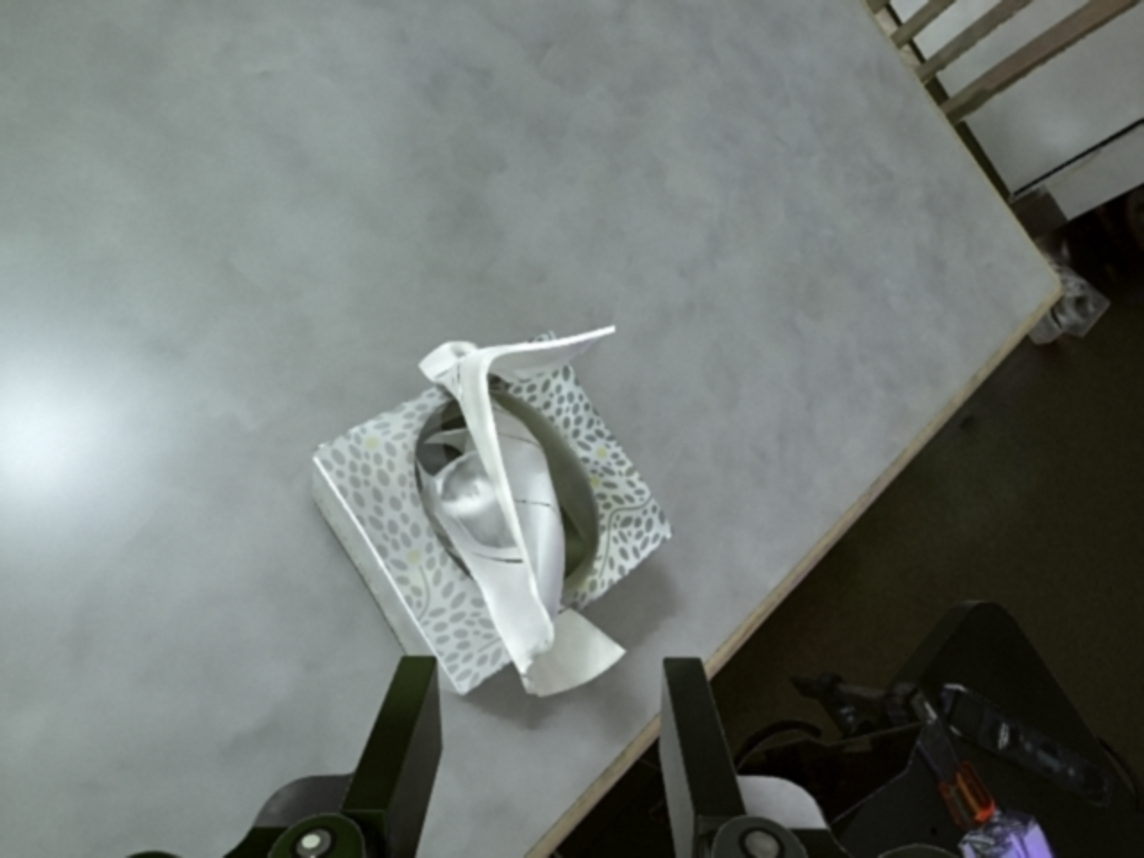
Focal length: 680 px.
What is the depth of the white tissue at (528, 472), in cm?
21.1
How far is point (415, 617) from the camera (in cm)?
25.1
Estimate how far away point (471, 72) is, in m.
0.468
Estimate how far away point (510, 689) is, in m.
0.383
